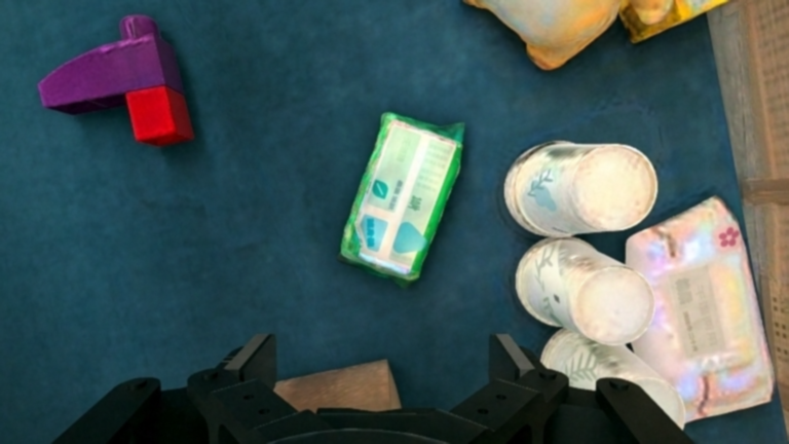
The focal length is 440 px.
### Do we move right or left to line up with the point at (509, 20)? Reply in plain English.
Right, I think.

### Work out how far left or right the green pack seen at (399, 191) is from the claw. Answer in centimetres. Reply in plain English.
It comes to 0.8 cm right.

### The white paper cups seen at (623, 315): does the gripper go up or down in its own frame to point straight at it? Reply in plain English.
You'd move down.

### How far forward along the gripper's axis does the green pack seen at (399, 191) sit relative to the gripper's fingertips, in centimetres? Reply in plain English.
16.5 cm in the pointing direction.

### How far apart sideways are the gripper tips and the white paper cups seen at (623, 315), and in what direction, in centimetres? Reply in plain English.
Around 15.4 cm right.

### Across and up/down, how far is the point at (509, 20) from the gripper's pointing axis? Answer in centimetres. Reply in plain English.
You'd move 8.7 cm right and 18.8 cm up.

